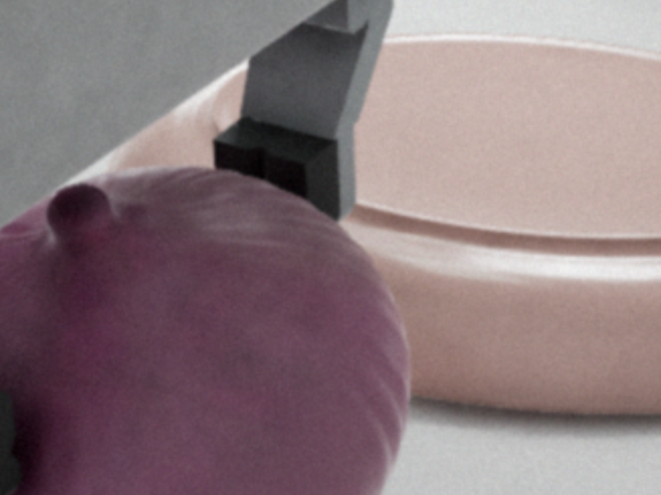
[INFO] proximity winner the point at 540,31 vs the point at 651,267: the point at 651,267
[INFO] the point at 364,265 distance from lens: 0.313 m
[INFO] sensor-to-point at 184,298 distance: 0.291 m
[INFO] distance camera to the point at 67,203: 0.289 m
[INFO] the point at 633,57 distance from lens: 0.537 m
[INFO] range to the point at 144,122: 0.276 m
